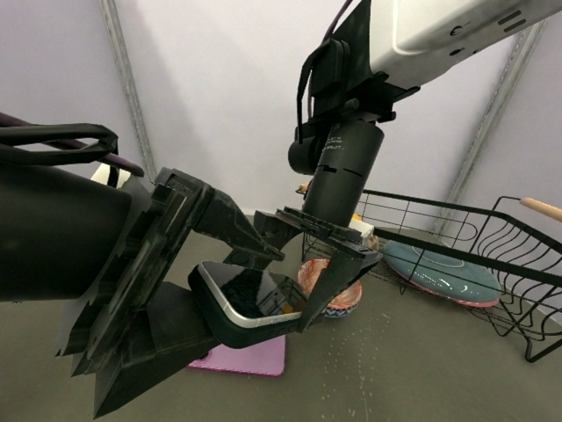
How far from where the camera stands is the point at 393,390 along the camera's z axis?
21.4 centimetres

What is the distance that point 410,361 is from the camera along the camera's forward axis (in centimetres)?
24.4

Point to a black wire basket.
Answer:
(538, 208)

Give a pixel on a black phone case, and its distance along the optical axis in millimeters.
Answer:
(218, 322), 94 millimeters

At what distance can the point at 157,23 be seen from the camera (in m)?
0.53

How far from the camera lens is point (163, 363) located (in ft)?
0.26

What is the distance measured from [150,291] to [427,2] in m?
0.21

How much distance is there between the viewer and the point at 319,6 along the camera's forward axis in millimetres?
470

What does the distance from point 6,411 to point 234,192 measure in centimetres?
62.3

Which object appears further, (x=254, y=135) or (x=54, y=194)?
(x=254, y=135)

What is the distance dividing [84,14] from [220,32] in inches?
14.95

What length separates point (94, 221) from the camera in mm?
69

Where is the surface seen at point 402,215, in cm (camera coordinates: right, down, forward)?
(49.9, 2.0, 66.9)

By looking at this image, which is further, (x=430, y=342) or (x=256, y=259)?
(x=430, y=342)

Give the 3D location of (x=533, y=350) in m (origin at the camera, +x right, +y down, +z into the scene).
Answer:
(0.411, 0.227, 0.266)

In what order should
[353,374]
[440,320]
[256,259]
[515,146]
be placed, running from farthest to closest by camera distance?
[515,146] → [440,320] → [353,374] → [256,259]

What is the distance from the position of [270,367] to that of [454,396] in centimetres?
24.0

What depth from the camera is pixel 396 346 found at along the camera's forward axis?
0.26 meters

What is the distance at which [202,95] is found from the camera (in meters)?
0.59
